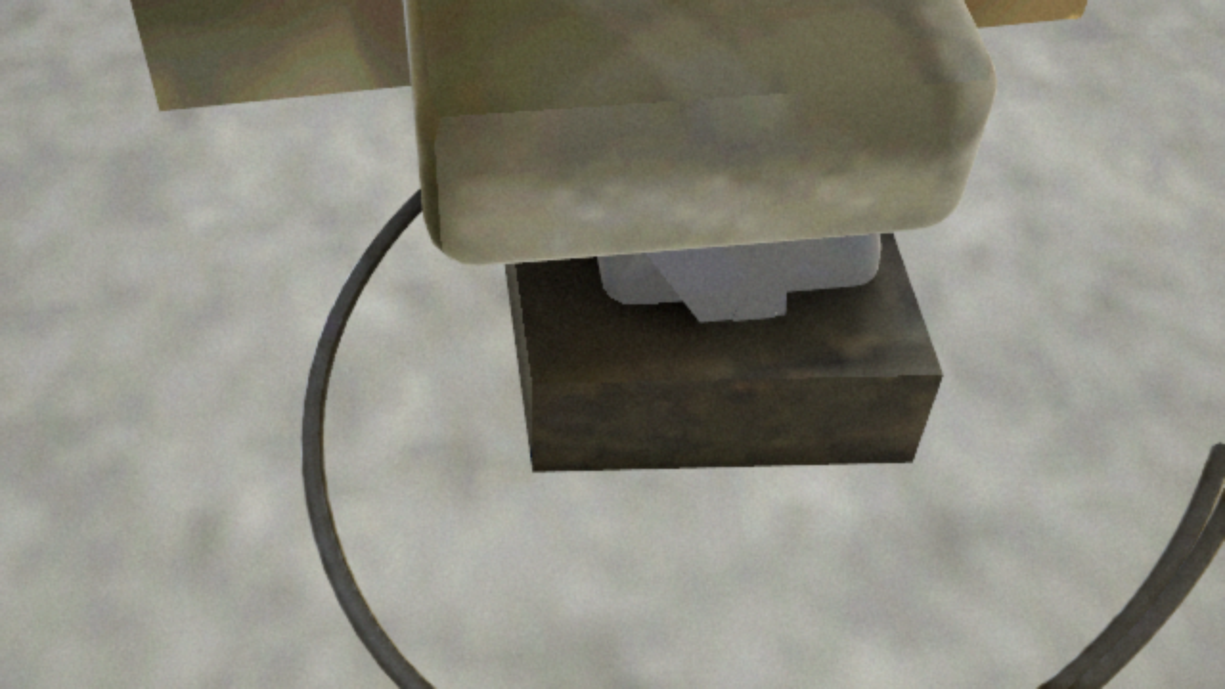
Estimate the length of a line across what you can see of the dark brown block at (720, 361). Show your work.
Actual size ≈ 6.8 cm
Edge pixels: (520, 378), (931, 344)
Size in the image = sqrt((931 - 520)^2 + (378 - 344)^2) = 412 px
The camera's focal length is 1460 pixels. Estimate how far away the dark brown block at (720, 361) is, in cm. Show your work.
Depth = focal length * actual size / size in the image = 1460 * 6.8 / 412 = 24.1 cm
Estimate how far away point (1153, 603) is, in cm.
23.4
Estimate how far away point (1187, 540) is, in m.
0.242
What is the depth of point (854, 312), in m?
0.245
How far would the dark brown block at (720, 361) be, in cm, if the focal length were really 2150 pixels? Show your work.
Depth = focal length * actual size / size in the image = 2150 * 6.8 / 412 = 35.5 cm
